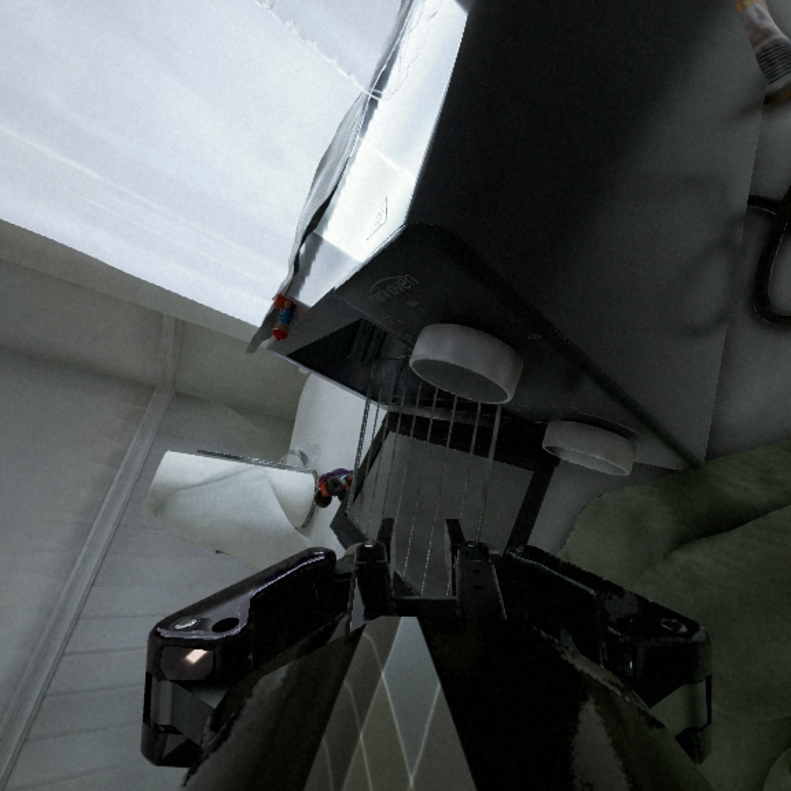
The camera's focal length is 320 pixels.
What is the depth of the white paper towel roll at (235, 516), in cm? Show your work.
Real size ≈ 16.4 cm
Edges: (229, 553), (244, 462)
Apparent size = √((244 - 229)² + (553 - 462)²) = 92 px
Depth = focal length · real size / apparent size = 320 · 16.4 / 92 = 57.0 cm
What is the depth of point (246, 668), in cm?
7.6
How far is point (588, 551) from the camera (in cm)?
19.5
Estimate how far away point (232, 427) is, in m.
1.411
